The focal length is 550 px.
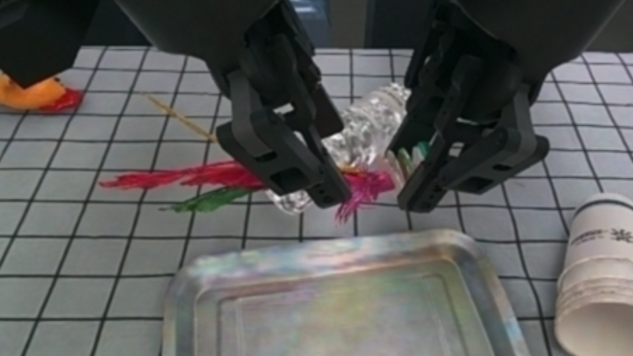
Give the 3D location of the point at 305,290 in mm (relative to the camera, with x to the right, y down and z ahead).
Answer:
(-7, 88, 428)

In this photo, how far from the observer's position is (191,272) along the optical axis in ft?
1.42

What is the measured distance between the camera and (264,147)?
236 millimetres

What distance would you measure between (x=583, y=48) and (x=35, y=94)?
20.03 inches

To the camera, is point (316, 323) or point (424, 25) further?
point (316, 323)

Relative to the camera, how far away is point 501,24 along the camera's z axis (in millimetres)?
238

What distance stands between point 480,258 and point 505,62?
0.735 ft

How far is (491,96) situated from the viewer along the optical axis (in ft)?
0.85

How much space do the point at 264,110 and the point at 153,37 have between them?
5.8cm

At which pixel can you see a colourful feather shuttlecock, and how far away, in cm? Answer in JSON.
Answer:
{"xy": [233, 174], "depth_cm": 32.3}

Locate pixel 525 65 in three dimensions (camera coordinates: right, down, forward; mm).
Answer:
(97, -52, 245)

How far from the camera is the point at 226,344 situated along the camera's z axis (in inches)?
15.69

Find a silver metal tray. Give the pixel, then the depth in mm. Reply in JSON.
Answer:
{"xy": [368, 339], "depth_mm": 400}

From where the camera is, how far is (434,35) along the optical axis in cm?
33.0

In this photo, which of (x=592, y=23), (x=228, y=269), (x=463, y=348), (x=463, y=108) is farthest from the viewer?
(x=228, y=269)

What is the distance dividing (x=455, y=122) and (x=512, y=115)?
0.04 m

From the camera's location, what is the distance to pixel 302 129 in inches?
10.77

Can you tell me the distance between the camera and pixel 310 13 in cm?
81.0

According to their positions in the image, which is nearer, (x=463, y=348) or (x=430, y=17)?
(x=430, y=17)
